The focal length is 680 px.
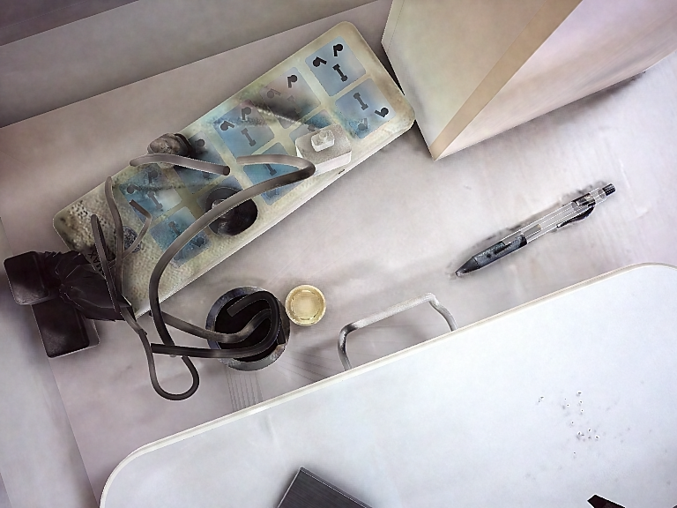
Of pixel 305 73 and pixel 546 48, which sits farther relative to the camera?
pixel 305 73

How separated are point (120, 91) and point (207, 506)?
0.318 metres

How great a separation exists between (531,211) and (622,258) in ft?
0.270

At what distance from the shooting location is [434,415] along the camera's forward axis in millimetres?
472

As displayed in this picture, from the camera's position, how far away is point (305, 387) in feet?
1.563

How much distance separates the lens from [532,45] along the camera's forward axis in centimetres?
30.0

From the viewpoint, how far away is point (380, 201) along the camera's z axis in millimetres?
539

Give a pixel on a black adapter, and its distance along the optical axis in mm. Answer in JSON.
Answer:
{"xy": [55, 317], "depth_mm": 492}

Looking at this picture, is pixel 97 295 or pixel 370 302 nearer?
pixel 97 295

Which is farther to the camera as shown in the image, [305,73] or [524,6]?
[305,73]

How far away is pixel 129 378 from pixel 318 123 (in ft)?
0.791

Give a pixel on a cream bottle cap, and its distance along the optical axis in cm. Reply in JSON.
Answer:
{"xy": [302, 302], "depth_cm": 52.9}

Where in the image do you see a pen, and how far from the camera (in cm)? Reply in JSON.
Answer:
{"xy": [517, 242], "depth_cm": 53.0}

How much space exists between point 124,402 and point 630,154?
0.443m

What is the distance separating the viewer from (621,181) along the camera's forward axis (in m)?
0.548

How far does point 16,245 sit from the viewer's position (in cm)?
52.4

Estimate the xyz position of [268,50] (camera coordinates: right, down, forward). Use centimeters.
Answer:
(-5.6, -16.1, 54.3)

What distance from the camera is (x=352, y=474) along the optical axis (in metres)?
0.467

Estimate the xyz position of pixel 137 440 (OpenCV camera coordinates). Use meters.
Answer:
(-0.152, 0.141, 0.518)

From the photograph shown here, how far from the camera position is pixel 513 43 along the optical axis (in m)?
0.318
